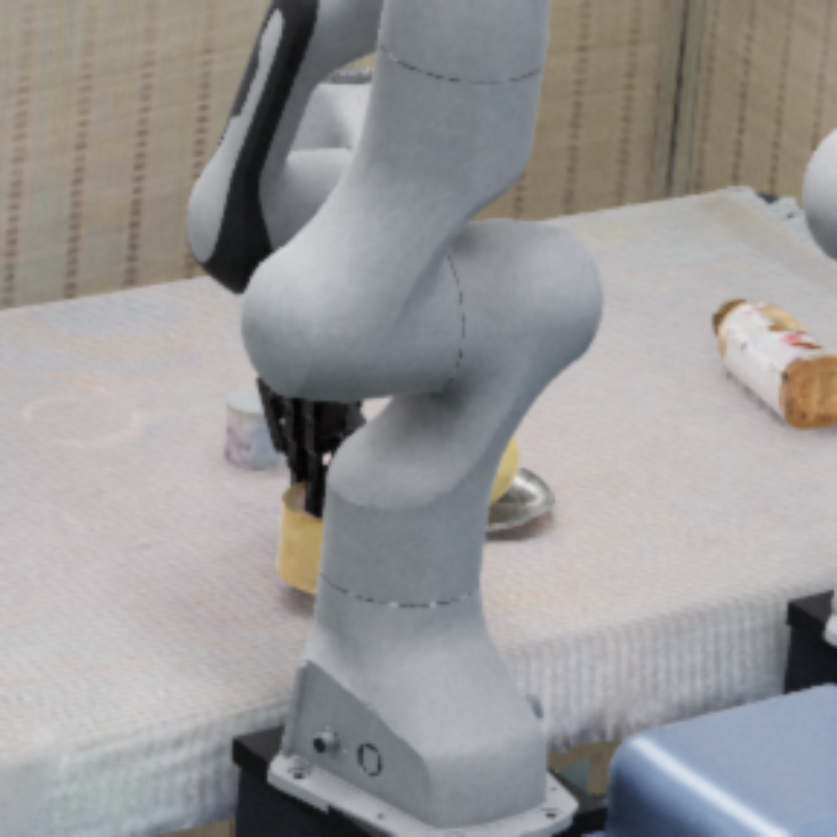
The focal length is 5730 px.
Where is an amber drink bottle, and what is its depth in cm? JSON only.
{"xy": [751, 326], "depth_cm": 463.6}
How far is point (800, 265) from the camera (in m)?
4.927
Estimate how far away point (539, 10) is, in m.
3.698
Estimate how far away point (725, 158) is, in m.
5.343
